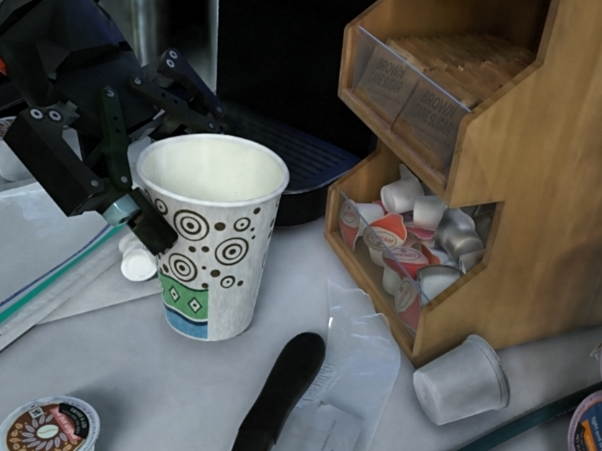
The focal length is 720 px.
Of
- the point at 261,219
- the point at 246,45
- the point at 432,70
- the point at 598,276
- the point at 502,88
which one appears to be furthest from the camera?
the point at 246,45

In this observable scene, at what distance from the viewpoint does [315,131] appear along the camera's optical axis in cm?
68.4

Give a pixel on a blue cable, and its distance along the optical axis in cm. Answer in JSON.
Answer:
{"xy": [530, 420], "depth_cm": 44.7}

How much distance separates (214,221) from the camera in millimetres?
406

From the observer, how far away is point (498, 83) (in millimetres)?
458

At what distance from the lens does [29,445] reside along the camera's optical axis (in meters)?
0.363

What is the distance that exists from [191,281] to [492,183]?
0.190 m

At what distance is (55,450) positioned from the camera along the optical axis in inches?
14.24

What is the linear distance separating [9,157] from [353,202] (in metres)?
0.307

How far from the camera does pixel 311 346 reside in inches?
18.72

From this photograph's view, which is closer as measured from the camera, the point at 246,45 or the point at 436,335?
the point at 436,335

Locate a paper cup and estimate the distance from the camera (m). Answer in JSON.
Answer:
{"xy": [189, 174], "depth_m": 0.474}

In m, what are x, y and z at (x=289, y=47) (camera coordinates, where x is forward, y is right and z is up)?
(0.666, -0.010, 0.165)

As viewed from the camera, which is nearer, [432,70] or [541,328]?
[432,70]

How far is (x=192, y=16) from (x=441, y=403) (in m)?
0.526

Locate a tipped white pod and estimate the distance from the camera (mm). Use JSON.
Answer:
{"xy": [485, 380], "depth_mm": 432}

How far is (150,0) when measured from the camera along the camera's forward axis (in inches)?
29.21

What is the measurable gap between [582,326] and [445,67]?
0.744 ft

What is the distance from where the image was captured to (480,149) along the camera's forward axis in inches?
15.89

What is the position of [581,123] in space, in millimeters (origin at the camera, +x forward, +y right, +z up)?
(421, 168, 61)
